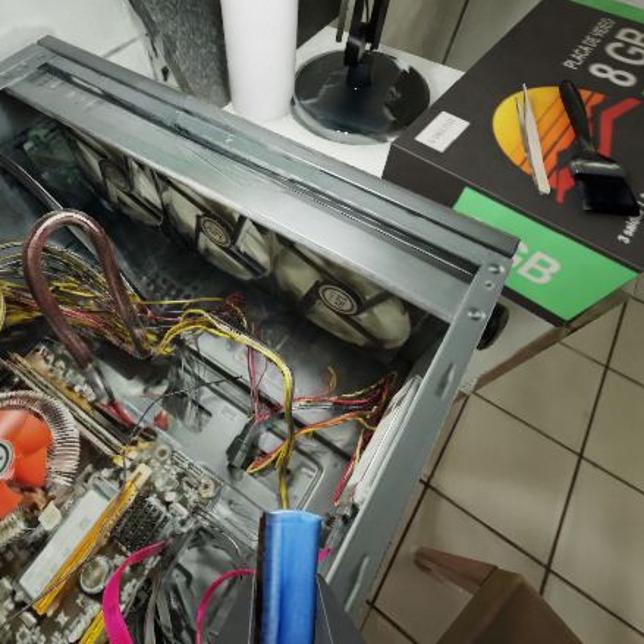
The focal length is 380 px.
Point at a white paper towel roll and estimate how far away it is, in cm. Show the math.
Position in the image: (272, 15)
Edges: (224, 30), (295, 30)
Apparent span = 295 − 224 = 71 px
Actual span ≈ 6.5 cm
Depth = focal length × actual span / apparent span = 380 × 6.5 / 71 = 34.8 cm
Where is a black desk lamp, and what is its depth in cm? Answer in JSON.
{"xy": [323, 99], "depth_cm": 40.1}
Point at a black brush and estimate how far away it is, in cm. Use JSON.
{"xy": [597, 185], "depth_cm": 24.4}
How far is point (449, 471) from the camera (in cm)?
102.2
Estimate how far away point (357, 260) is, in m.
0.210
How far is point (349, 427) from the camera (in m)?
0.321
